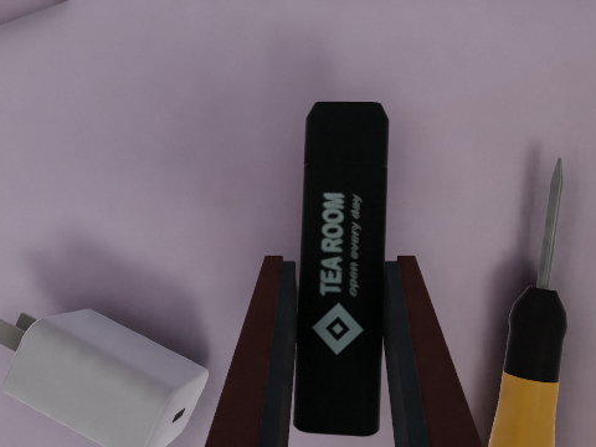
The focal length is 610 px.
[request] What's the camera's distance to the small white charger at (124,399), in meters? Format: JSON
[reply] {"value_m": 0.169}
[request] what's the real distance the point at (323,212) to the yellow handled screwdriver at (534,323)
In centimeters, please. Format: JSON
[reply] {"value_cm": 7.2}
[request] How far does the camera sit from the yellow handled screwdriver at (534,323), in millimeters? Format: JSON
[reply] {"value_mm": 170}
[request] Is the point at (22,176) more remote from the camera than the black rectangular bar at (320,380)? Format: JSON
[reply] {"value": true}
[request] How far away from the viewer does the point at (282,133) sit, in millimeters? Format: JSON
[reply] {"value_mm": 207}
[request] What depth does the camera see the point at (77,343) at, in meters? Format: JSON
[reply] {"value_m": 0.175}
